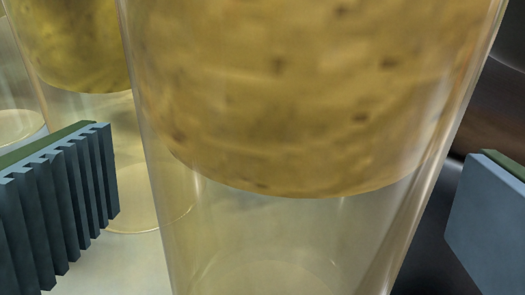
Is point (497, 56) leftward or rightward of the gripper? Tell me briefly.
Hmm, right.
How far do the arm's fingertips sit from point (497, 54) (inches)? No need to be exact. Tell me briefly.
Close to 13 inches.
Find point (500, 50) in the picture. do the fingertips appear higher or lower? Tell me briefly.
The fingertips are lower in the picture.
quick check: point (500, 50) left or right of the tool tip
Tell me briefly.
Confirmed: right.
